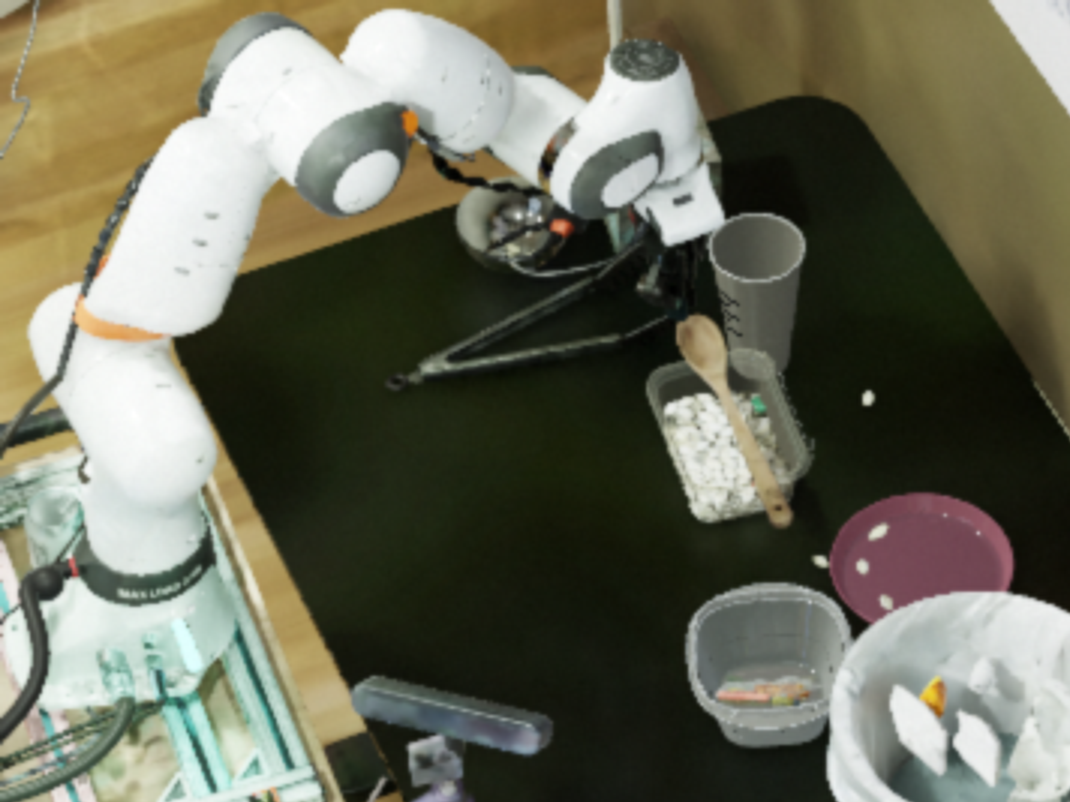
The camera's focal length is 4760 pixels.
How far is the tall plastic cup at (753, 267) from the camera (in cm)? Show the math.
Real span: about 14.1 cm
Endpoints: (742, 348), (761, 213)
Apparent span = sqrt((761 - 742)^2 + (348 - 213)^2) = 136 px
Distance = focal length * real span / apparent span = 4760 * 14.1 / 136 = 493.5 cm
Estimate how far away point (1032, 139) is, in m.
4.743
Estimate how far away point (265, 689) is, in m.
4.614
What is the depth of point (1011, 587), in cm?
479.8
